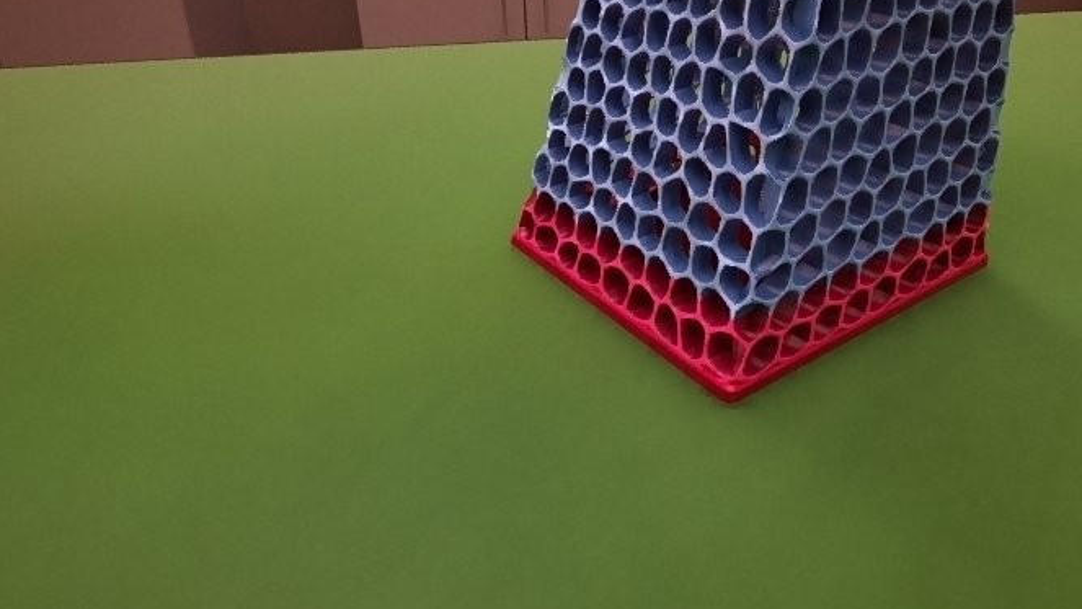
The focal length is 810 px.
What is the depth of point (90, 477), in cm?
22.5
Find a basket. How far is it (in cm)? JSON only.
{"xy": [829, 173], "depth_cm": 23.5}
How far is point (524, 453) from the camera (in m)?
0.23
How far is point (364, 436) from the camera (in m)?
0.23
